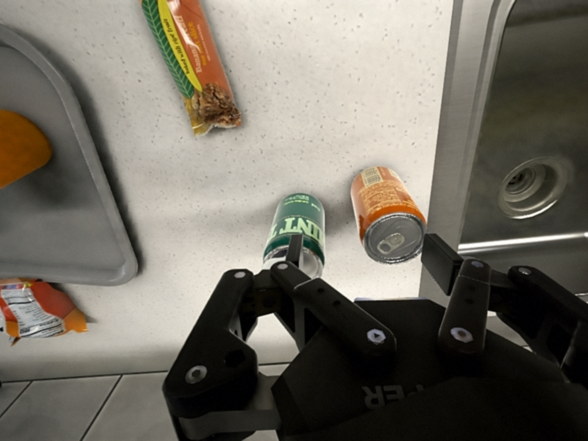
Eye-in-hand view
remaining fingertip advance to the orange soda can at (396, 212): 1.1 inches
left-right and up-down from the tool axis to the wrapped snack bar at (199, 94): left: 5.2 inches, then up: 3.9 inches
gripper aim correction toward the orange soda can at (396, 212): right: 1.3 inches, then up: 0.4 inches
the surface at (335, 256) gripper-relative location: left: 0.2 inches, then down: 4.0 inches, then forward: 6.2 inches
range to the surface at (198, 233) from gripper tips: 9.8 inches
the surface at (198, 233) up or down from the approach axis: down
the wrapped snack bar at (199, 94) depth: 8.7 inches
